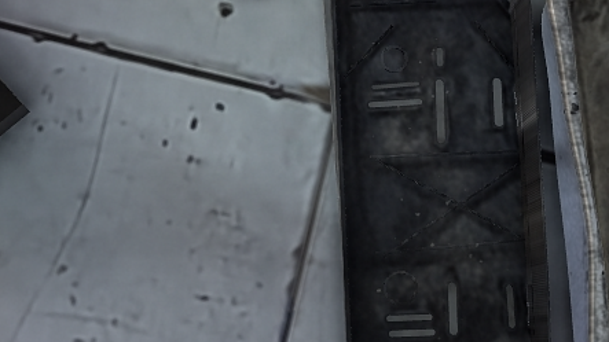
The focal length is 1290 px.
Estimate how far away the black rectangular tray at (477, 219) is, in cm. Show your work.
Real size ≈ 12.5 cm
Edges: (339, 217), (544, 207)
Size in pixels = √((544 − 339)² + (217 − 207)²) = 205 px
Depth = focal length × real size / size in pixels = 1290 × 12.5 / 205 = 78.7 cm
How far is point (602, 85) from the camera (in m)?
0.822
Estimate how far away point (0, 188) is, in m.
0.762
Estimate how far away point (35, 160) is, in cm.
76.6
